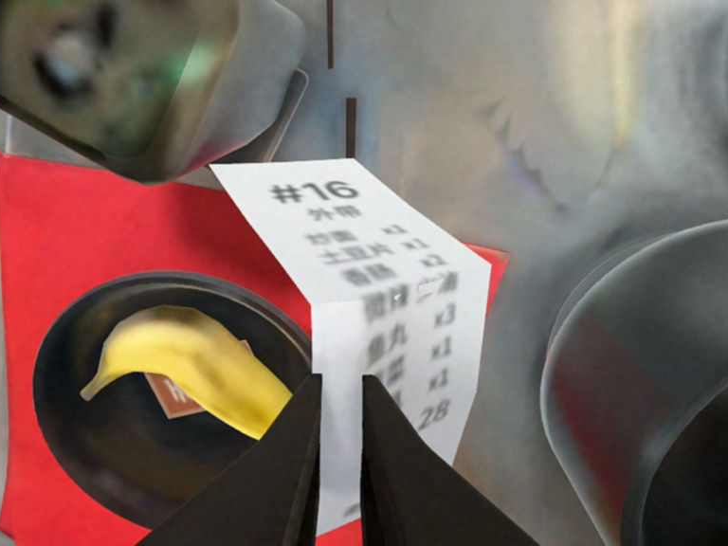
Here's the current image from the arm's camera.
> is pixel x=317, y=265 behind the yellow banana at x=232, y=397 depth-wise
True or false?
false
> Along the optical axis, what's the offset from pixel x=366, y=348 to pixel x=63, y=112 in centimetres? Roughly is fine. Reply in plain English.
Relative to pixel x=366, y=348, pixel x=63, y=112 is further back by 4 centimeters.
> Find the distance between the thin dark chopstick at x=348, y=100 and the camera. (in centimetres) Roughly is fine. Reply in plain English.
The thin dark chopstick at x=348, y=100 appears at a camera distance of 32 centimeters.
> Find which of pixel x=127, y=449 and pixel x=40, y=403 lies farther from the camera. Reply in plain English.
Comparing pixel x=40, y=403 and pixel x=127, y=449, the more distant object is pixel x=127, y=449.
